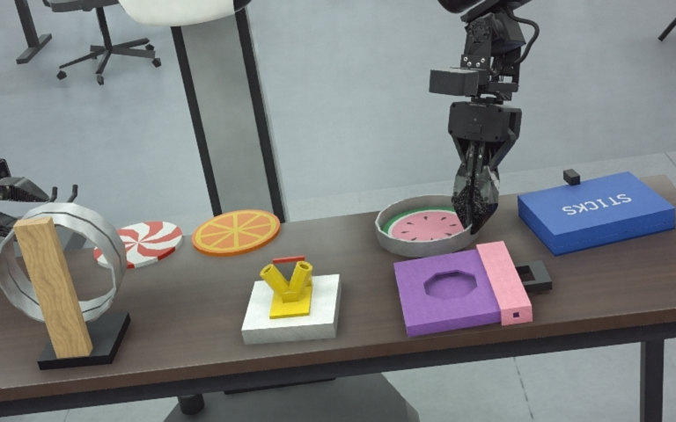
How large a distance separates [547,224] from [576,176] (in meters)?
0.121

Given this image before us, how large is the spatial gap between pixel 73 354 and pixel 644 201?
0.751m

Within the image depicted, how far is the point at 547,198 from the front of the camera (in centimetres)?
124.8

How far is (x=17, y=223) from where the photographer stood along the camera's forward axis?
1.019 metres

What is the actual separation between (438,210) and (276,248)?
239 millimetres

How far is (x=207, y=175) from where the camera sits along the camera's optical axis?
183.8cm

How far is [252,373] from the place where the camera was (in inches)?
42.65

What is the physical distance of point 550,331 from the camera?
3.442ft

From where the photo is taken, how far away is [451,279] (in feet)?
3.768

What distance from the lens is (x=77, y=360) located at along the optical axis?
1091mm

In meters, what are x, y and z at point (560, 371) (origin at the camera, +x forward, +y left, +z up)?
(2.387, -0.582, -0.420)

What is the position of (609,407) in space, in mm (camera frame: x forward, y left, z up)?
(2237, -666, -482)

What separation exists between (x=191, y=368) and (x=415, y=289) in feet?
0.937

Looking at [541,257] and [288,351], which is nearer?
[288,351]

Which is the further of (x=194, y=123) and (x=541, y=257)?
(x=194, y=123)

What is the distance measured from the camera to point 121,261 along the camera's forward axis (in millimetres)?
1086

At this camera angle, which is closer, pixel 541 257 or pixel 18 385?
pixel 18 385
